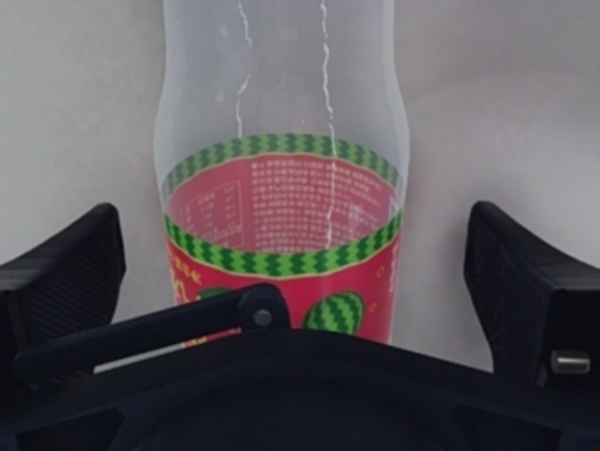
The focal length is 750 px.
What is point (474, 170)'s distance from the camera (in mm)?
218

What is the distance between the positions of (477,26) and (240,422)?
13.1 centimetres

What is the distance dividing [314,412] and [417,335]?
5.76 inches

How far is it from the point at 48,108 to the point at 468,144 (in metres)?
0.126

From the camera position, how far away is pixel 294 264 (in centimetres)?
16.9

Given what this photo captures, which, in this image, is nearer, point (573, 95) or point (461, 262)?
point (573, 95)

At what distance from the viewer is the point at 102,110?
22.6cm

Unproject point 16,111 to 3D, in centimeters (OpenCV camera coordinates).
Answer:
(-8.7, -3.5, 23.0)

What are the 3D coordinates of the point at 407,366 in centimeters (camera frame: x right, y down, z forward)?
(1.7, 2.2, 12.0)

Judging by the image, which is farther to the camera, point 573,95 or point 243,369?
point 573,95

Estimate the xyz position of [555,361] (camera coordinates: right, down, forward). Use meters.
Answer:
(0.048, 0.026, 0.142)

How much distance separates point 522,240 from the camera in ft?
0.572

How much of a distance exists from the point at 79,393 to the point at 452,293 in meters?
0.146

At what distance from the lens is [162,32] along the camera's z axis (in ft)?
0.690

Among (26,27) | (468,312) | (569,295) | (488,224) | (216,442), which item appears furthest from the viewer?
(468,312)

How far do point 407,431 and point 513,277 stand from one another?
60 millimetres

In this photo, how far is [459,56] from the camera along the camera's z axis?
0.202 meters

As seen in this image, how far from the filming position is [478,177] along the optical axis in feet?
0.720

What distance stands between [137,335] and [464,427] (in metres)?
0.058

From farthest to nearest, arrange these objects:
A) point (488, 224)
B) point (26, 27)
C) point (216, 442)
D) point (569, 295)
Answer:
1. point (26, 27)
2. point (488, 224)
3. point (569, 295)
4. point (216, 442)

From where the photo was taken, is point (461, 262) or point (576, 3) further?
point (461, 262)

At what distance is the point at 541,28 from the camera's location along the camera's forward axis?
0.195 metres

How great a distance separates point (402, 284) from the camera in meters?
0.243
